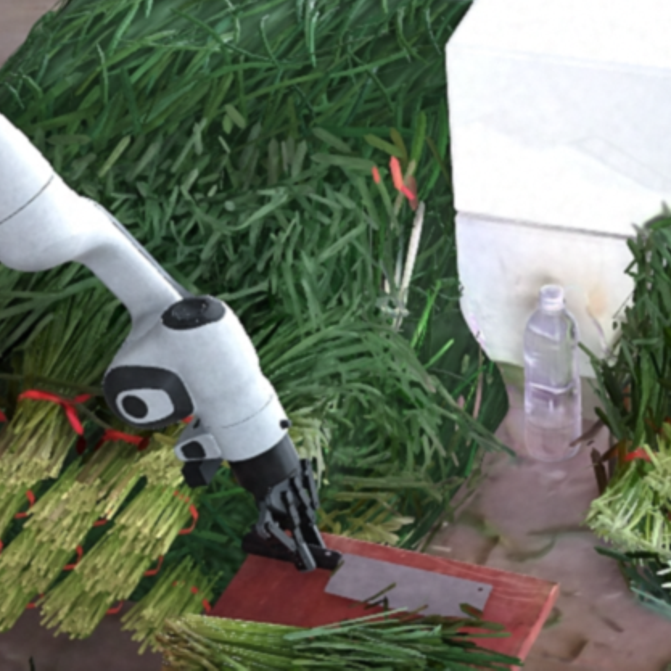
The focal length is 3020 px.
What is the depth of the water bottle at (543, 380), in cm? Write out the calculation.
Real span ≈ 7.0 cm
Edges: (524, 380), (579, 380)
Span in pixels = 579 - 524 = 55 px
Depth = focal length × real span / span in pixels = 3020 × 7.0 / 55 = 384.4 cm
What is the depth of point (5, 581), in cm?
372.4
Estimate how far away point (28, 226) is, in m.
3.248
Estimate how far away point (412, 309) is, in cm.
380.5
